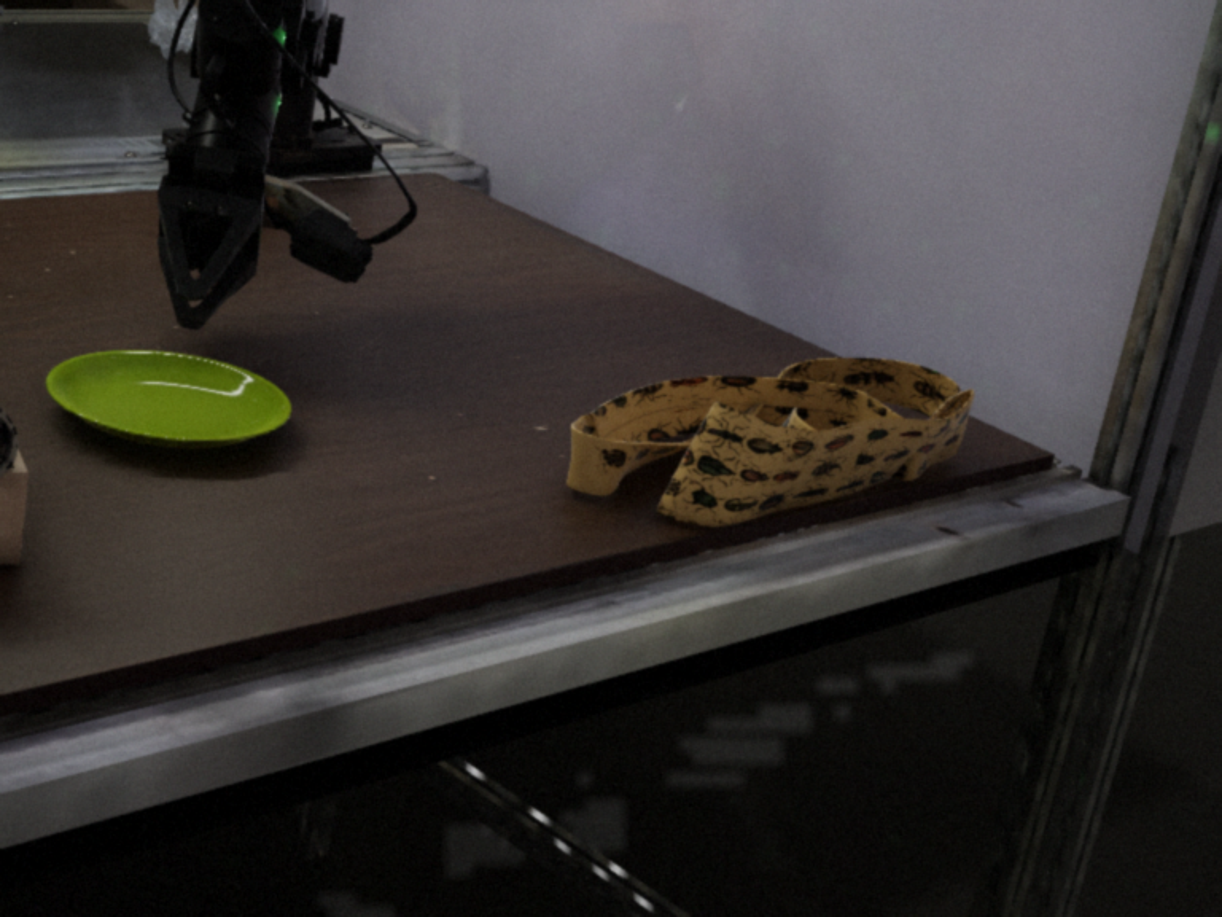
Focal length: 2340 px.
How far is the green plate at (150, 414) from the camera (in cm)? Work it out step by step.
True size ≈ 15.0 cm
Edges: (46, 384), (290, 415)
Size in the image = √((290 - 46)² + (415 - 384)²) = 246 px
Distance from the camera = focal length · true size / size in the image = 2340 · 15.0 / 246 = 142.7 cm
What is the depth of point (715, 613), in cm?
141.0
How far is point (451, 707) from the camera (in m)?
1.267
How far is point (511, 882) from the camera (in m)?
2.490
